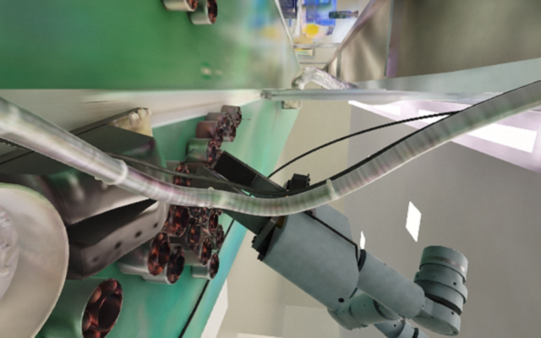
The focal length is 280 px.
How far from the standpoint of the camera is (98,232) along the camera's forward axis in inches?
6.85

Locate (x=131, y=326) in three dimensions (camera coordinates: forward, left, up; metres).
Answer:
(0.304, 0.150, -0.170)

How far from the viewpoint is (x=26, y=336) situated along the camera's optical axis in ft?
0.444

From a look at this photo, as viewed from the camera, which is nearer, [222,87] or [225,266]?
[222,87]

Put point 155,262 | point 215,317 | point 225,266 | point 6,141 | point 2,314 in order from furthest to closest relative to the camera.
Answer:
point 215,317, point 225,266, point 155,262, point 2,314, point 6,141

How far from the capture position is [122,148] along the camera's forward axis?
0.183 meters

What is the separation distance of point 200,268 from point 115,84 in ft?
1.003

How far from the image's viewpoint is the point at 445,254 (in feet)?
1.154

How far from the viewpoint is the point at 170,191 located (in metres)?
0.161

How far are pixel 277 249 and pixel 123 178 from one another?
157mm

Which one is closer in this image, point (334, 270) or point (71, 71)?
point (71, 71)

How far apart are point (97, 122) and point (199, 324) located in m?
0.420

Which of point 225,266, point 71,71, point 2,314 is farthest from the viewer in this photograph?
point 225,266

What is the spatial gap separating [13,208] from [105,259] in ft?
0.188

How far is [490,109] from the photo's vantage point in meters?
0.137

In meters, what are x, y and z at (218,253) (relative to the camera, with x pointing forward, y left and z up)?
(0.588, 0.108, -0.175)

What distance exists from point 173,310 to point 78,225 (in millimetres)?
284

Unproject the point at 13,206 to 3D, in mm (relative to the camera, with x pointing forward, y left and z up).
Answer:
(143, 130, -19)

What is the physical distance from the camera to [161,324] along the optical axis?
36.8 centimetres

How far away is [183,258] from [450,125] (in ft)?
1.018

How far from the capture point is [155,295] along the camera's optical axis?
35.1 cm

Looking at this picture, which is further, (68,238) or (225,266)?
(225,266)

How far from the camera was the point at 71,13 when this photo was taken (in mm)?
216
